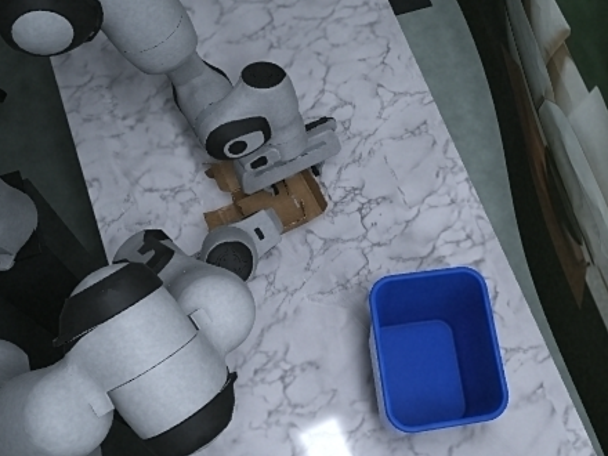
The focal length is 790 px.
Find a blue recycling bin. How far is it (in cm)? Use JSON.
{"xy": [455, 362], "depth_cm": 142.5}
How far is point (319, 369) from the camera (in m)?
1.39
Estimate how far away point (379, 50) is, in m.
1.66
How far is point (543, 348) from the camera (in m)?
1.46
